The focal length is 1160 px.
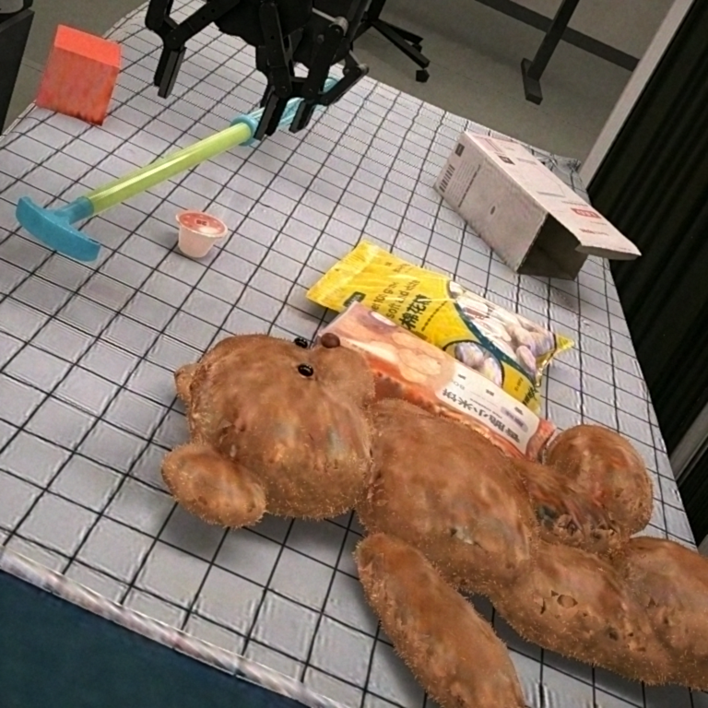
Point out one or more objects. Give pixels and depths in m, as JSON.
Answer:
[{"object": "white light bulb box", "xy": [542, 204], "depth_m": 1.336}, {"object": "orange red cube", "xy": [76, 70], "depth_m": 1.200}, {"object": "brown teddy bear", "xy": [462, 522], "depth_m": 0.771}]

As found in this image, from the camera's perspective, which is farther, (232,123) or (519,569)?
(232,123)

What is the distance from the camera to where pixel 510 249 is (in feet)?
4.494

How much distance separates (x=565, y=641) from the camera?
779mm

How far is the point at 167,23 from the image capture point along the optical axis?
2.734 feet

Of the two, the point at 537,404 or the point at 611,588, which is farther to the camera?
the point at 537,404

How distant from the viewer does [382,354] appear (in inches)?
38.21

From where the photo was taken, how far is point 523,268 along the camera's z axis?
1381 mm

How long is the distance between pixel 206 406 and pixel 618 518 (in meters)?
0.336

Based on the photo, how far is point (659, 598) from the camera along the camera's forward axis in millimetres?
784

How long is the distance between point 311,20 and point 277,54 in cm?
3.4

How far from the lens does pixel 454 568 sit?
30.34 inches

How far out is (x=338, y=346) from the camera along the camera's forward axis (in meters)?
0.816

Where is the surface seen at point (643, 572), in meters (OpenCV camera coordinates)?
(0.200, 0.151, 0.798)

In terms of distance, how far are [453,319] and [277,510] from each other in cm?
35.6

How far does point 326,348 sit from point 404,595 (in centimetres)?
18.4

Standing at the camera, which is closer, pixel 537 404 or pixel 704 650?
pixel 704 650

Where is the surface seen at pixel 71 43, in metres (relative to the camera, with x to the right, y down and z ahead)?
(-0.294, -0.322, 1.205)
